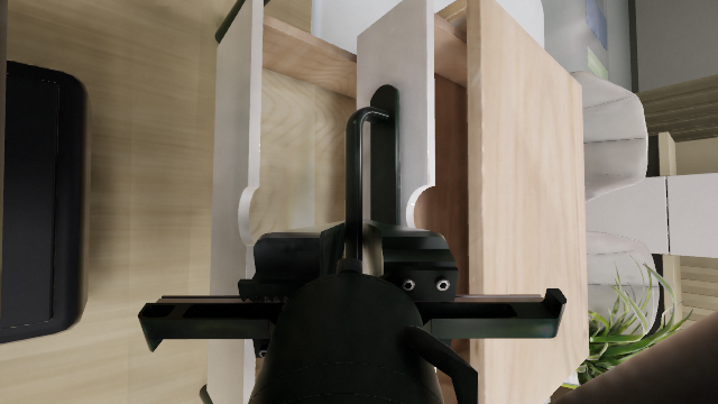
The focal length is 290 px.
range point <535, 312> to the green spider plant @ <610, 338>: 626 millimeters.
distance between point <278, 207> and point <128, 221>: 792 millimeters.
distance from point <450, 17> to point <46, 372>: 1135 millimeters.
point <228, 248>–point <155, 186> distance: 829 millimeters.
